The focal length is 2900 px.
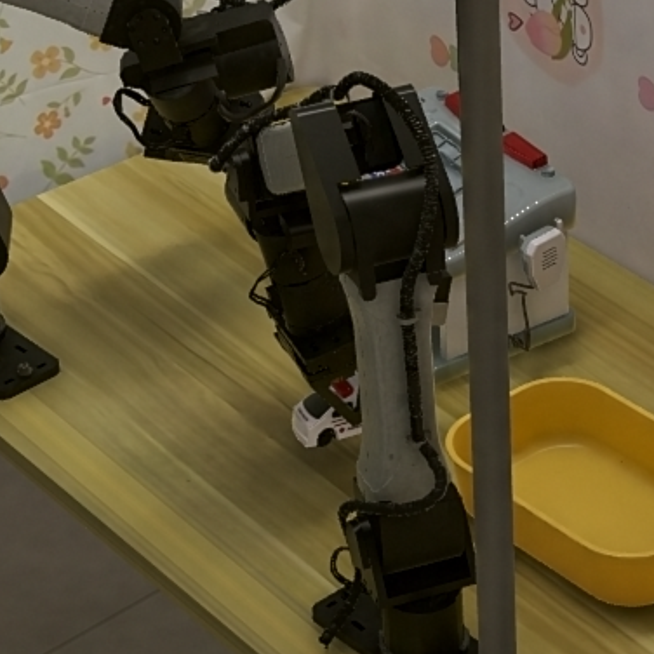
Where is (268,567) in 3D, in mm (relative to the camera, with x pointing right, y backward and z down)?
(-47, -2359, 196)

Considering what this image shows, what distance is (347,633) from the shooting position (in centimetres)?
226.8

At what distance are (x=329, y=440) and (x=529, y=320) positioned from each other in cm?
25.5

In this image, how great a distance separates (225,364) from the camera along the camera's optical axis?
2.607m

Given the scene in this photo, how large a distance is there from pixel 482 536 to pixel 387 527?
394 mm

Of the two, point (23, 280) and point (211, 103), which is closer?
point (211, 103)

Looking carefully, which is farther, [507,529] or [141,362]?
[141,362]

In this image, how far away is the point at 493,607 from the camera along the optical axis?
70.93 inches

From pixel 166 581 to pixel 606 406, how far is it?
1.309ft

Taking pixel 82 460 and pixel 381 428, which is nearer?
pixel 381 428

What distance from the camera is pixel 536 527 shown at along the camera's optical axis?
2.311 m

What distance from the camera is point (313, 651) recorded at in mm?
2268

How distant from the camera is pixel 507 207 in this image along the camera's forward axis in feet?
8.283

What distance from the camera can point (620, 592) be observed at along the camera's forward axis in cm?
227.4

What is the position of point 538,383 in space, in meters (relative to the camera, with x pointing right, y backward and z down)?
(0.178, -2.447, 0.048)

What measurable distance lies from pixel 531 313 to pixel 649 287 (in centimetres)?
14.5

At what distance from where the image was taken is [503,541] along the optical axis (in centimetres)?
177.4
